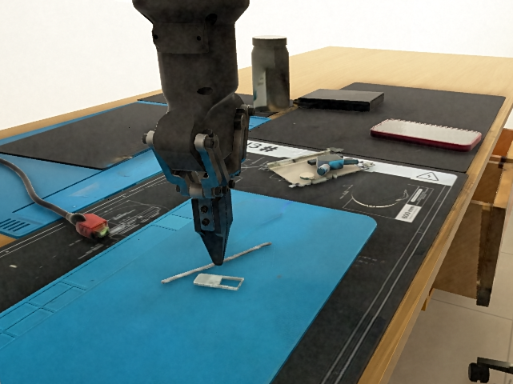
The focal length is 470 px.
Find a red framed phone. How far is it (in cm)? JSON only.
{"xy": [427, 134], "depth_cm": 69.2}
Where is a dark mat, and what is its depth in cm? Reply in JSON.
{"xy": [82, 142], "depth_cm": 67.6}
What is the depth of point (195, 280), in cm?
36.2
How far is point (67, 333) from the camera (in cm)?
31.1
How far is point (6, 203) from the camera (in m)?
0.494
